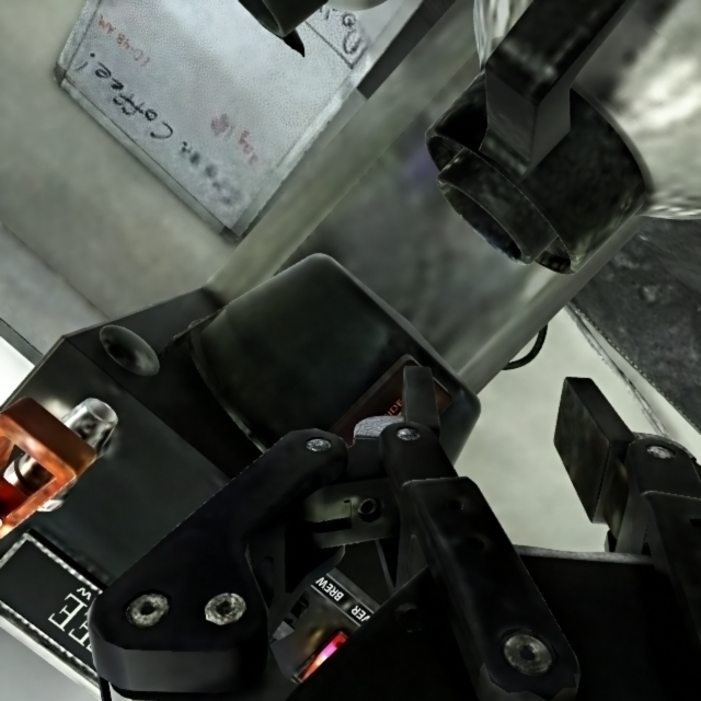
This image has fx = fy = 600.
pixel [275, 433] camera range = 25.3 cm
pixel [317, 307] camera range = 26.8 cm
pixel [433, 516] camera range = 9.1 cm
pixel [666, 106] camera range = 22.1 cm
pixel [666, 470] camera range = 11.4 cm
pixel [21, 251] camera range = 70.3 cm
